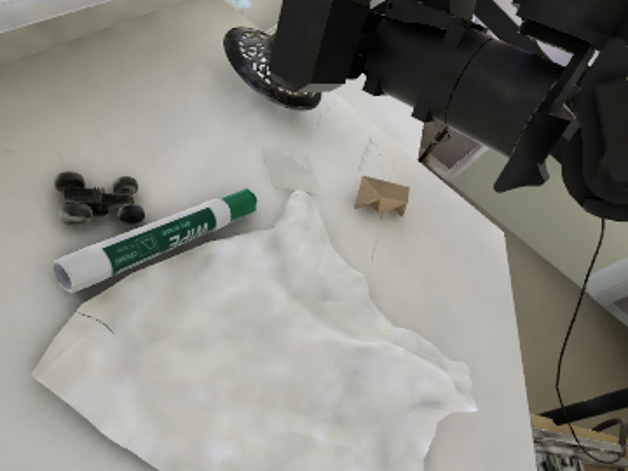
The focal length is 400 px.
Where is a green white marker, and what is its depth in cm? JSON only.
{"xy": [88, 269], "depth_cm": 17.4}
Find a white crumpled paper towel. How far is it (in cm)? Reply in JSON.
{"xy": [252, 346], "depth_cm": 20.6}
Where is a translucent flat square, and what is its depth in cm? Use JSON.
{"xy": [293, 166], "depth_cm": 32.5}
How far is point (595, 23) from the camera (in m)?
0.19
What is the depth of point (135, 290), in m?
0.19
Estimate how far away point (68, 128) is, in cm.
22.5
